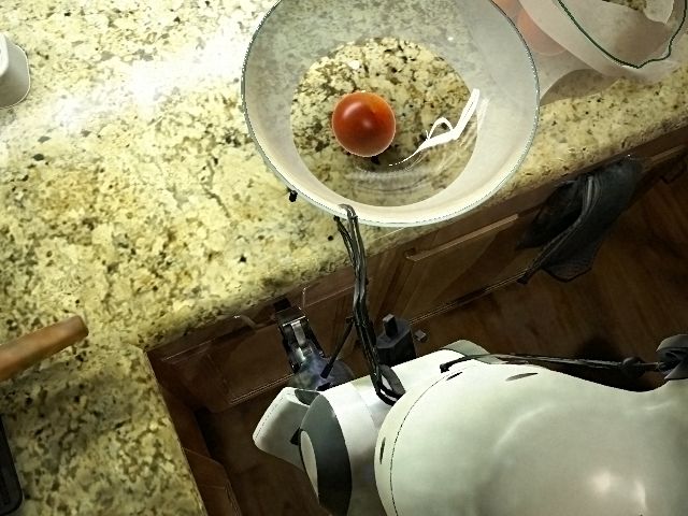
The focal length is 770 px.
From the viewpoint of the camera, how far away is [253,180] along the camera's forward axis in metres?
0.824

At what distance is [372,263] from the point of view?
37.09 inches

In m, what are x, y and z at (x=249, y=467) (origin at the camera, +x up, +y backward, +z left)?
(-0.440, -1.610, 0.198)

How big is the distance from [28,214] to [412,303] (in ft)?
2.510

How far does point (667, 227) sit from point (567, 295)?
309 millimetres

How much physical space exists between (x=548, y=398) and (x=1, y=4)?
81.6cm

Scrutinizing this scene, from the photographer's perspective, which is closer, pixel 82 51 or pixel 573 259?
pixel 82 51

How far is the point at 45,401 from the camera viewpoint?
74.2cm

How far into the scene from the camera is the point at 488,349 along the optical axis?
171.3 centimetres

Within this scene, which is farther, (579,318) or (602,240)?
(579,318)

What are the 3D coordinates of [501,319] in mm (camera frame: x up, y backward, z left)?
(-140, -1735, -357)

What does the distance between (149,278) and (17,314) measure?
0.439 ft

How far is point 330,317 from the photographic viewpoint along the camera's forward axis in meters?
1.206

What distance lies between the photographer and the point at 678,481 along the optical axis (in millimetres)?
282

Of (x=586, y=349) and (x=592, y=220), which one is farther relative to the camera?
(x=586, y=349)

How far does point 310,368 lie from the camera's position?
0.777 metres

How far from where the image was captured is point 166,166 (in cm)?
82.3
